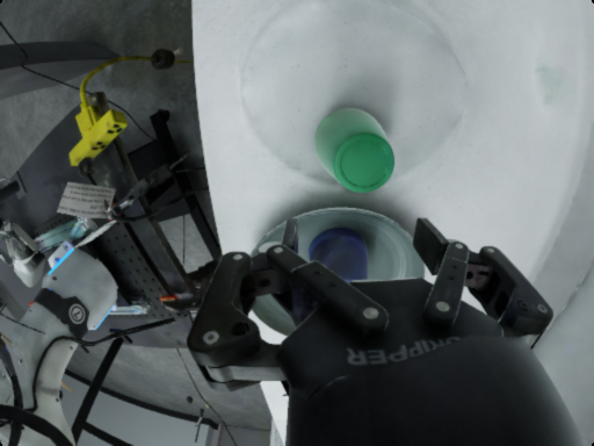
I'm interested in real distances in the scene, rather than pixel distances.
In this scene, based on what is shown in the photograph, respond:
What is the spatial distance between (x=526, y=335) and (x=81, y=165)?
0.468m

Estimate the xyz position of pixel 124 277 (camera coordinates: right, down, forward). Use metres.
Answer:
(-0.346, 0.108, 0.422)

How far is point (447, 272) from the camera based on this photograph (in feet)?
0.289

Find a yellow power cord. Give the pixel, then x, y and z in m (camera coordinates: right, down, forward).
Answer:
(137, 57), at (-0.341, -0.353, 0.387)

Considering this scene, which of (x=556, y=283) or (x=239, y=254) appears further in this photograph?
(x=556, y=283)

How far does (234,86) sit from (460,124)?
0.847 ft

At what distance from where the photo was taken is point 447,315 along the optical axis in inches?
2.68

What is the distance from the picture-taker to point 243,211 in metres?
0.310

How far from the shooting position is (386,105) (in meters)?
0.239

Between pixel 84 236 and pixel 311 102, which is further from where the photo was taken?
pixel 84 236

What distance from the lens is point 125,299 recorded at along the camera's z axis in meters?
0.416

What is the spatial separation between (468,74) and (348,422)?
0.327 meters

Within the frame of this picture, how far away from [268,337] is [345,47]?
0.468 metres

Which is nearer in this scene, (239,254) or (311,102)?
(239,254)

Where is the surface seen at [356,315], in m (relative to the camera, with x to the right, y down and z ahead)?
(0.018, 0.028, 0.073)

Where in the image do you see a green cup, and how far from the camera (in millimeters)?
[343,132], 194 millimeters

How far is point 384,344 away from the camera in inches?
2.69

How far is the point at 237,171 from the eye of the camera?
0.930 ft

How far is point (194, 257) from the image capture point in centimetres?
146.4
